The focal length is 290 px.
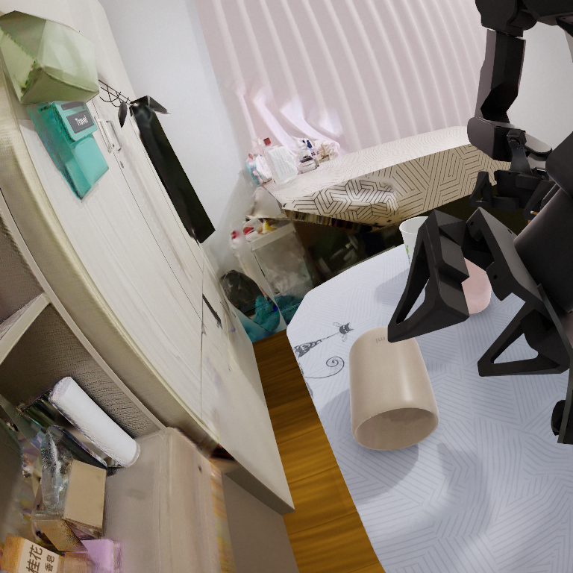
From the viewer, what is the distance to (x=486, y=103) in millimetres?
509

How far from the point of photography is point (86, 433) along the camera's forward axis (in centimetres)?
34.1

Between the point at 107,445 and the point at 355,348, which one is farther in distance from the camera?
the point at 107,445

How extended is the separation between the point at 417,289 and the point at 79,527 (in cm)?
54.1

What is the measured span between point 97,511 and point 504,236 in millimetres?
575

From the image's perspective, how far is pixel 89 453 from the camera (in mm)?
376

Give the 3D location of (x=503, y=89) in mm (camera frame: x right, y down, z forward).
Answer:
(515, -467, 438)

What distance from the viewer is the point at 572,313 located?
110mm

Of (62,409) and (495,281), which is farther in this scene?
(62,409)

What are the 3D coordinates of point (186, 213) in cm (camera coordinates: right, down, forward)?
(-28.6, -20.9, 77.8)

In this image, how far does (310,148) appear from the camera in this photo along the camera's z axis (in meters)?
1.15

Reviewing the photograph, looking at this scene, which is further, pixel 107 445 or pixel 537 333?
pixel 107 445

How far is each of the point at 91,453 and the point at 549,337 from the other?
0.63 meters

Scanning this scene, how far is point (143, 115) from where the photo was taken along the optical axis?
631mm

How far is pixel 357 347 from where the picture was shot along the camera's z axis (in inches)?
10.76

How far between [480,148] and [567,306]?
2.205ft

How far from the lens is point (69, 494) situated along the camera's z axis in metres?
0.27
